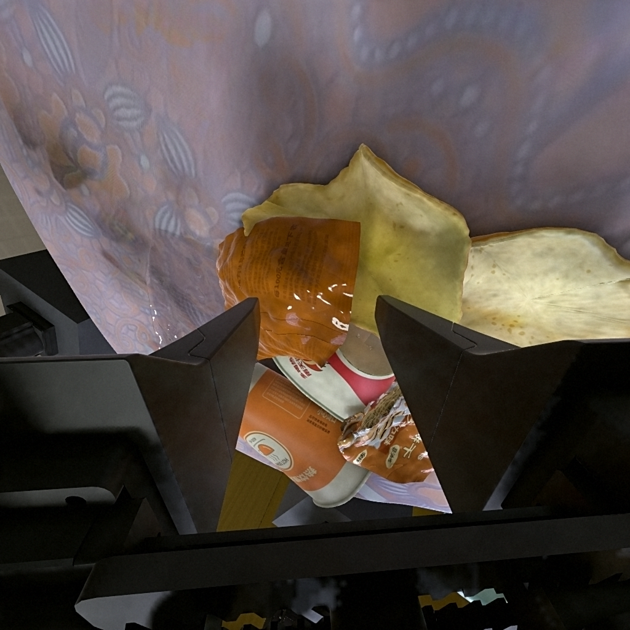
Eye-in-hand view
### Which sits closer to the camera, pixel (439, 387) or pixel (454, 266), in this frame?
pixel (439, 387)

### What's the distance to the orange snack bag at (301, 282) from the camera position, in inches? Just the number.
5.1

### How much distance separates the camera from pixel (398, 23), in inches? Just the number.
4.8

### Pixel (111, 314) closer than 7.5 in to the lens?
no

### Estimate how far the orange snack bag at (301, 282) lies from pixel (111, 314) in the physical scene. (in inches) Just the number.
11.2

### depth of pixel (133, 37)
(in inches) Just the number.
6.5

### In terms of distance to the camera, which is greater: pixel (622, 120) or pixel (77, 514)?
pixel (622, 120)

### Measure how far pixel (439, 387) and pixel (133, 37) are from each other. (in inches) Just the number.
9.9

